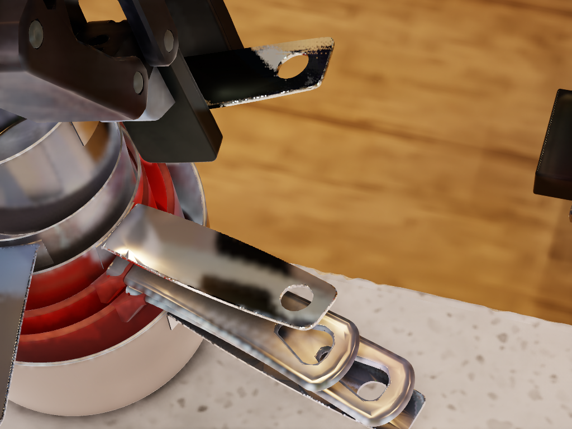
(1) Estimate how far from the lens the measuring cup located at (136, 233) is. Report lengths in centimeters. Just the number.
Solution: 55.9
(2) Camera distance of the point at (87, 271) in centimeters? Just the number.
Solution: 56.6
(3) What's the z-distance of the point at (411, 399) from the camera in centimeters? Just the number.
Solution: 54.4
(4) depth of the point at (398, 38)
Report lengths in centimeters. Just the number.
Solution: 172.9
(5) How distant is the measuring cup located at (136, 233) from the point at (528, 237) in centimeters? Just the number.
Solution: 109.2
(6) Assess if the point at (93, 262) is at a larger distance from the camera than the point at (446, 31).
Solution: no
